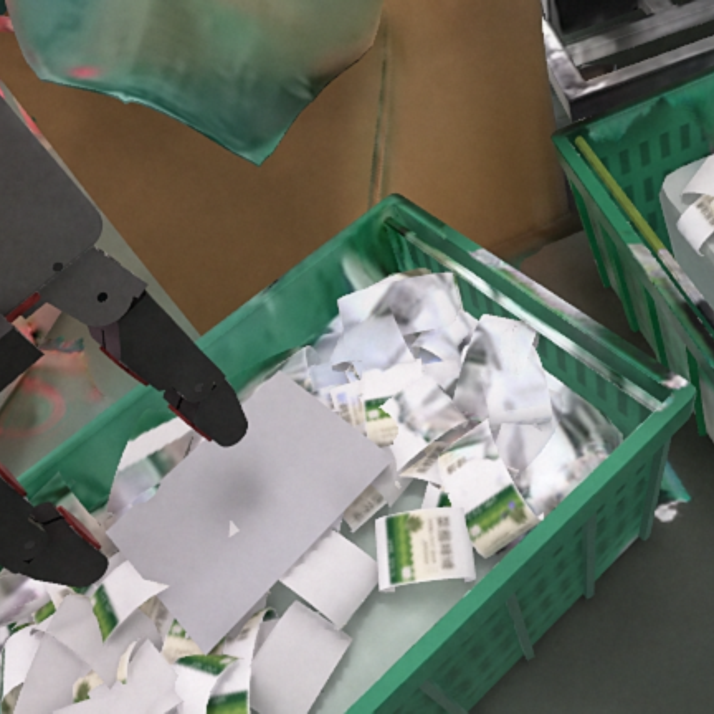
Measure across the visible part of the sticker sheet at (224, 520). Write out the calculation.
True size ≈ 18.3 cm
Endpoints: (164, 584), (331, 410)
Size in pixels = √((331 - 164)² + (584 - 410)²) = 241 px
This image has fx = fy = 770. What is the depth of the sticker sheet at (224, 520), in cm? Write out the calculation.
Depth = focal length × true size / size in pixels = 770 × 18.3 / 241 = 58.5 cm
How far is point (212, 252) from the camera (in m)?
0.880
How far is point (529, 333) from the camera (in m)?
0.665
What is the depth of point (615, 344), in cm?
61.4
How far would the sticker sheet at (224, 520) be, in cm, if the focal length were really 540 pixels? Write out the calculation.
Depth = focal length × true size / size in pixels = 540 × 18.3 / 241 = 41.0 cm
